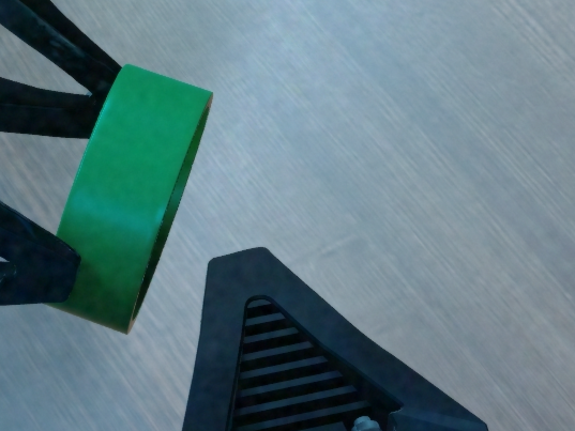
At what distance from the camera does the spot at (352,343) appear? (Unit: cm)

Approximately 51.6 centimetres.

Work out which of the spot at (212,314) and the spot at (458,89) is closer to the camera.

The spot at (212,314) is nearer.

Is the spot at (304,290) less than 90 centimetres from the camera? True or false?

true

